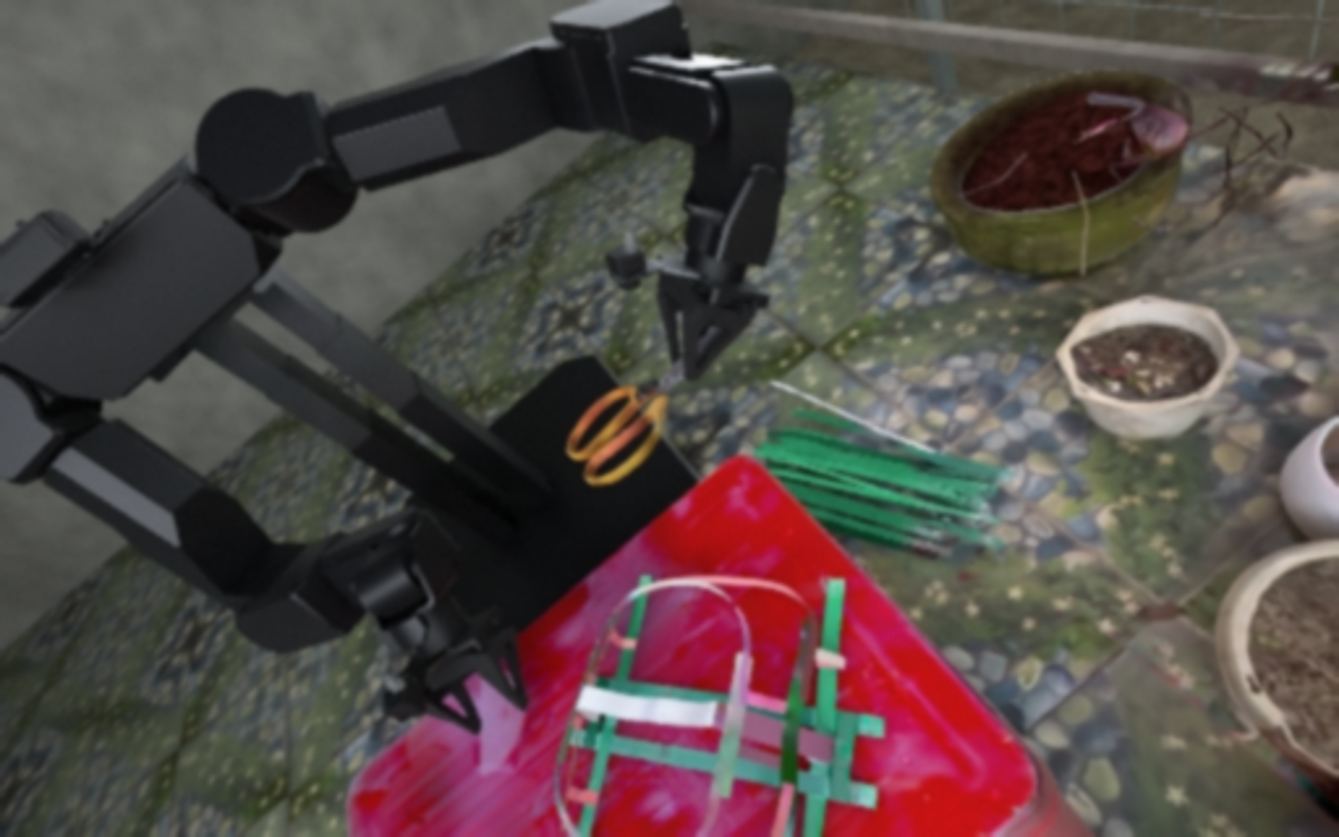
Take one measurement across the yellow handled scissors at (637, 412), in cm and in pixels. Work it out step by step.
Physical span ≈ 12.6 cm
Edge pixels: (588, 462), (682, 369)
Span in pixels = √((682 − 588)² + (462 − 369)²) = 132 px
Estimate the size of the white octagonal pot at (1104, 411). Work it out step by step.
Physical span ≈ 20.3 cm
Edge pixels: (1098, 311), (1200, 413)
Span in pixels = √((1200 − 1098)² + (413 − 311)²) = 144 px
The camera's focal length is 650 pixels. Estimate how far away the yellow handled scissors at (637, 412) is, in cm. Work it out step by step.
Distance from the camera = focal length × physical span ÷ span in pixels = 650 × 12.6 ÷ 132 = 62.0 cm
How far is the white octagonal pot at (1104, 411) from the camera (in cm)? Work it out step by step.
Distance from the camera = focal length × physical span ÷ span in pixels = 650 × 20.3 ÷ 144 = 91.6 cm
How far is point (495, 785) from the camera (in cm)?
66.8
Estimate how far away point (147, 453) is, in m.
0.74
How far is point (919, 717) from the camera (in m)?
0.52
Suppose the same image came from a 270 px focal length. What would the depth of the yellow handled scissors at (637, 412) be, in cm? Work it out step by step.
Distance from the camera = focal length × physical span ÷ span in pixels = 270 × 12.6 ÷ 132 = 25.8 cm
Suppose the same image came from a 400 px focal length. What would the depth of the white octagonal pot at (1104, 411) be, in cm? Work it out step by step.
Distance from the camera = focal length × physical span ÷ span in pixels = 400 × 20.3 ÷ 144 = 56.4 cm
